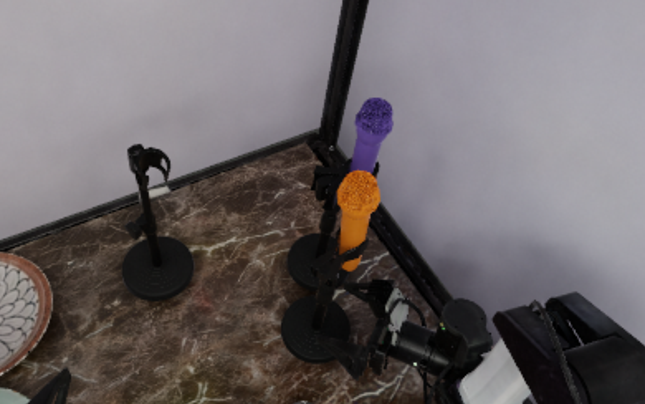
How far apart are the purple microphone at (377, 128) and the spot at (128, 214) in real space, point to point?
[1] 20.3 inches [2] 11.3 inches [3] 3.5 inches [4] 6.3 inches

1

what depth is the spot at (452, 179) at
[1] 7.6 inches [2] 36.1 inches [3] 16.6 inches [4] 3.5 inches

2

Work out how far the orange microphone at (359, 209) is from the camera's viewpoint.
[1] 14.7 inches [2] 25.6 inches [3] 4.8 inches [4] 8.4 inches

2

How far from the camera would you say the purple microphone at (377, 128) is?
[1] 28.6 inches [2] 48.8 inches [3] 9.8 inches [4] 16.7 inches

1

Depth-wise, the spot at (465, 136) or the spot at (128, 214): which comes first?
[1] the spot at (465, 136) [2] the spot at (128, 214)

1

